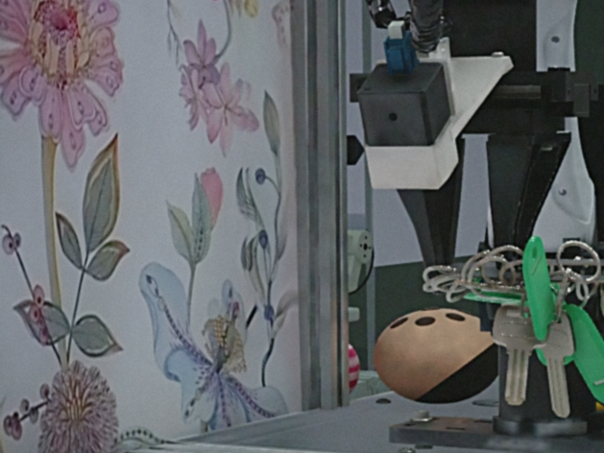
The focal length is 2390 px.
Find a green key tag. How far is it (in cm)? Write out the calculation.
Location: (534, 265)
Edge pixels: (497, 309), (550, 331)
Apparent size = √((550 - 497)² + (331 - 309)²) = 57 px
Actual size ≈ 2.5 cm
Depth = focal length × actual size / apparent size = 2390 × 2.5 / 57 = 104.8 cm
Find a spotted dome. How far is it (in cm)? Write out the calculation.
Location: (447, 356)
Edge pixels: (435, 307), (435, 403)
Apparent size = 403 - 307 = 96 px
Actual size ≈ 7.9 cm
Depth = focal length × actual size / apparent size = 2390 × 7.9 / 96 = 196.7 cm
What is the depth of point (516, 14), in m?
1.070
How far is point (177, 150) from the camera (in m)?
1.713
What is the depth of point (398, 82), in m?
0.995
